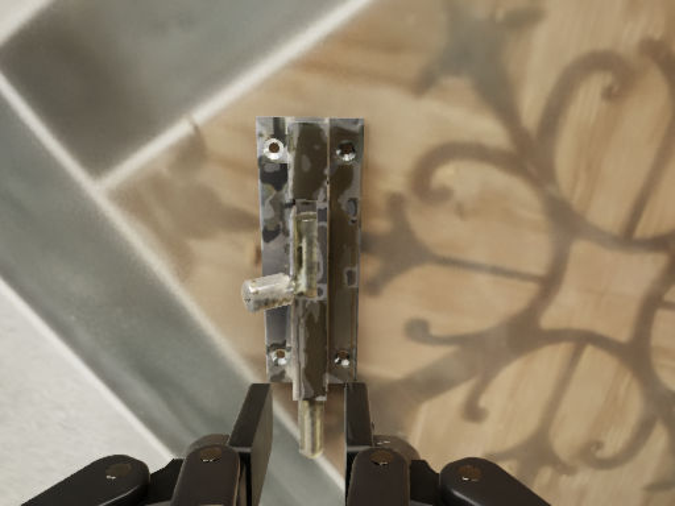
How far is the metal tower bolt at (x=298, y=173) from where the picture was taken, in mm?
~156 millimeters
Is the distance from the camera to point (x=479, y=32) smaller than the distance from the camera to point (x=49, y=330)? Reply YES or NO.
YES
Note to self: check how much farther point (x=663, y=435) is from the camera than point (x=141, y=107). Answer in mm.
~43 millimeters
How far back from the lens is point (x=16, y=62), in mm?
~158 millimeters
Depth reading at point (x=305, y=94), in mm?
~161 millimeters
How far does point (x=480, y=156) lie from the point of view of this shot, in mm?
~167 millimeters
